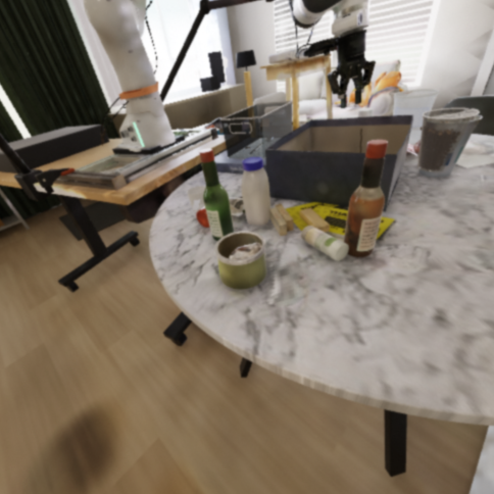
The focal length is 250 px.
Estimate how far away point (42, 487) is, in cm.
85.3
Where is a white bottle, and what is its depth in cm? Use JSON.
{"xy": [257, 199], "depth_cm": 50.3}
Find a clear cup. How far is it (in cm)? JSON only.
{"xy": [447, 122], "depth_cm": 52.4}
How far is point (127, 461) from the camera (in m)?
0.875
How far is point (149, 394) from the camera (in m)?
1.051
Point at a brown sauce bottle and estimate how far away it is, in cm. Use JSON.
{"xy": [367, 227], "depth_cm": 38.2}
